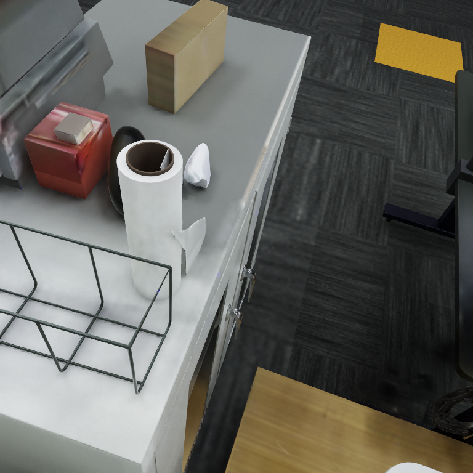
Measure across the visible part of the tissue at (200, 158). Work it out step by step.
Physical span ≈ 6.2 cm
Edges: (194, 185), (205, 143)
Apparent span = √((205 - 194)² + (185 - 143)²) = 43 px
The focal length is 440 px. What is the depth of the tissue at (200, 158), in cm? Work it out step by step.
Depth = focal length × physical span / apparent span = 440 × 6.2 / 43 = 63.4 cm
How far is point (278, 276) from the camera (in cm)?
176.1
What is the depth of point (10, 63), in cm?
53.0
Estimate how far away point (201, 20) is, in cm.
73.1
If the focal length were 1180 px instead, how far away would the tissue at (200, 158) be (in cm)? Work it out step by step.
Depth = focal length × physical span / apparent span = 1180 × 6.2 / 43 = 170.1 cm
